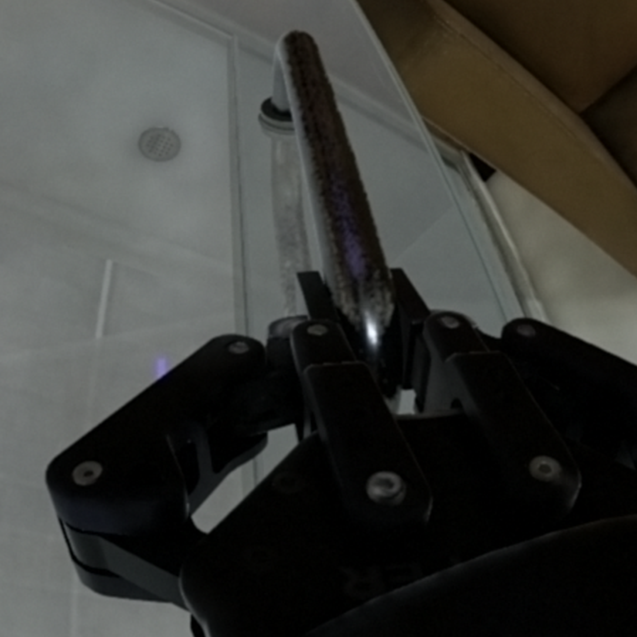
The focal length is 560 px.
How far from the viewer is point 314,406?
0.320 feet

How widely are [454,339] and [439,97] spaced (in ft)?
1.697

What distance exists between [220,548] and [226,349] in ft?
0.174

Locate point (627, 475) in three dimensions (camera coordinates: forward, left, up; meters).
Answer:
(0.085, -0.054, -0.028)

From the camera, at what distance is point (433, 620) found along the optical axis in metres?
0.039

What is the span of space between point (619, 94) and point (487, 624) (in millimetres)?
1068

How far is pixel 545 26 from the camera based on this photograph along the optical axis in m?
0.733

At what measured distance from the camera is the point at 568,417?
127mm

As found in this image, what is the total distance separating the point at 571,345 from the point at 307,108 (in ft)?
0.415

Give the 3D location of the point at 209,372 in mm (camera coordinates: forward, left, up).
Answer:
(109, 22, -11)

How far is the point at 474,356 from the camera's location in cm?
10.7

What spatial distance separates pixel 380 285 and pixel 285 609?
3.71 inches

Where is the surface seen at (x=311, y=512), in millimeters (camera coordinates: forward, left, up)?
(80, 1, -29)

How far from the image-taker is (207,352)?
0.383 feet

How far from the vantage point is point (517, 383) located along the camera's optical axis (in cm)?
9.9

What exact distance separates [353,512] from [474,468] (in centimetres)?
2.6

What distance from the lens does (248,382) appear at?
0.118 metres

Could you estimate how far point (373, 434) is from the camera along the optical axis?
0.086 meters
